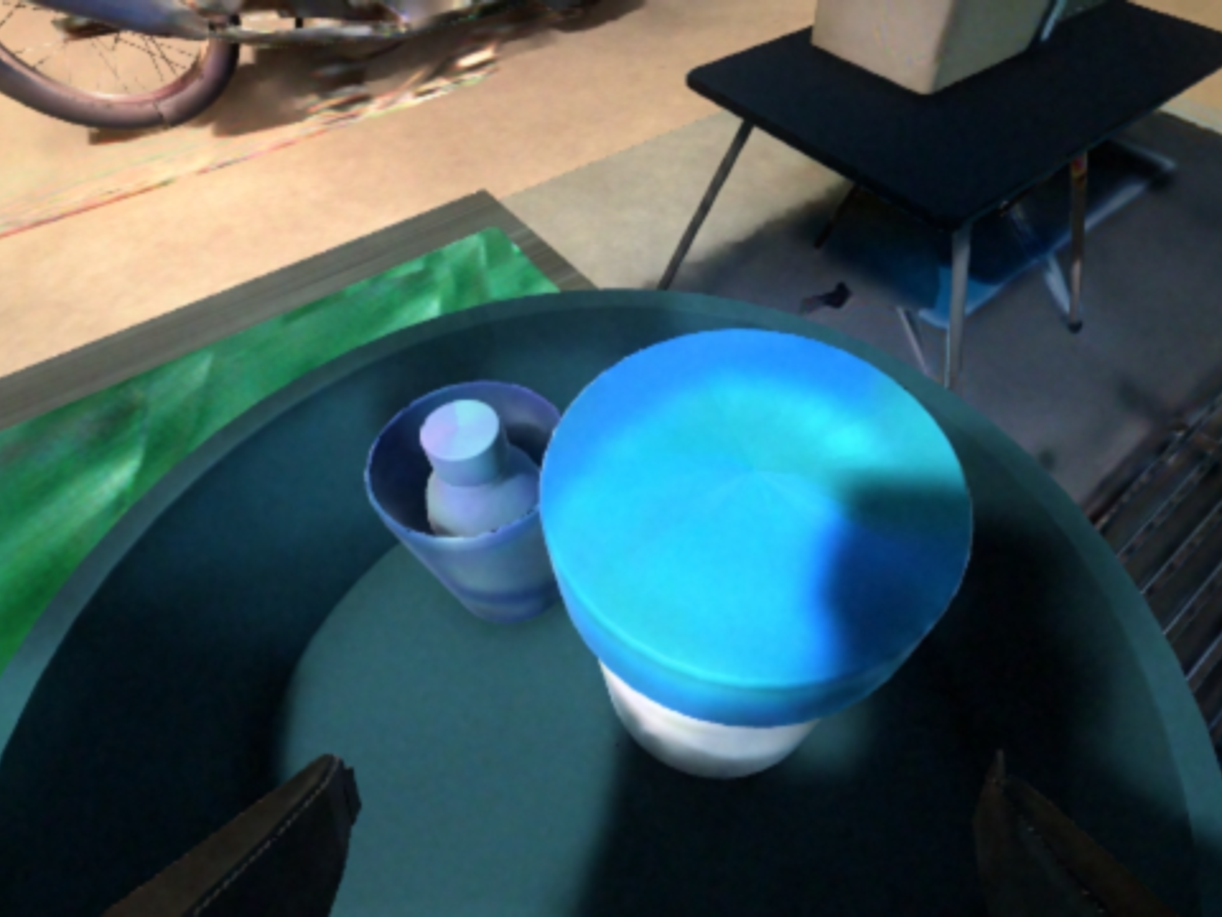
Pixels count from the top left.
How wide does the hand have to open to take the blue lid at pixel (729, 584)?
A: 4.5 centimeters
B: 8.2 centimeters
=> B
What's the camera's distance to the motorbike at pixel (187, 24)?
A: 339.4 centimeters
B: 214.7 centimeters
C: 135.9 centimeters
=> C
